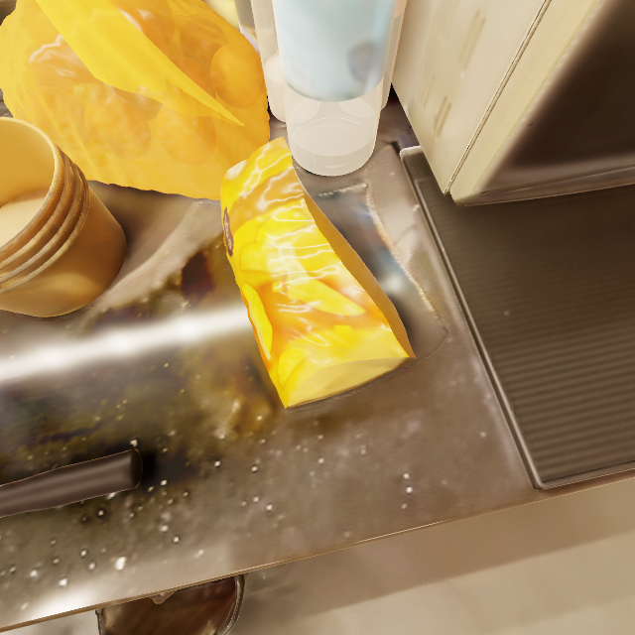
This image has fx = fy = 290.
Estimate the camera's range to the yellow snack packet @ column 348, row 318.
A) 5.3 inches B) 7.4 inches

B)

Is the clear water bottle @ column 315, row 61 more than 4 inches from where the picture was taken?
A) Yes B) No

A)

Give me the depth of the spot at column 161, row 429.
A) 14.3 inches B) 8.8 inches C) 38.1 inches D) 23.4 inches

B)

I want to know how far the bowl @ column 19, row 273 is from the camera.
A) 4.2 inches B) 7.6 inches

B)

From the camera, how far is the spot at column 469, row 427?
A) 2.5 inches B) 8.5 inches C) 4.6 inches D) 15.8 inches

B)

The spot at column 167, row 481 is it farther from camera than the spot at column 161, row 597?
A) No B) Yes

A)

